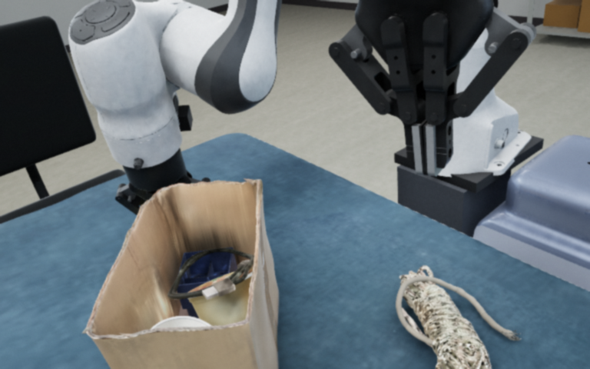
### Kindly provide the distance between the black cable located at (x=223, y=290) and the surface at (x=12, y=241). Reply in plain English.
About 21 in, straight-line.

### Report the depth value at the black cable located at (x=223, y=290). Reply in plain English.
19 in.

### Depth check: is the surface at (x=31, y=19) in front of the surface at (x=45, y=208) from the camera's point of view?
no

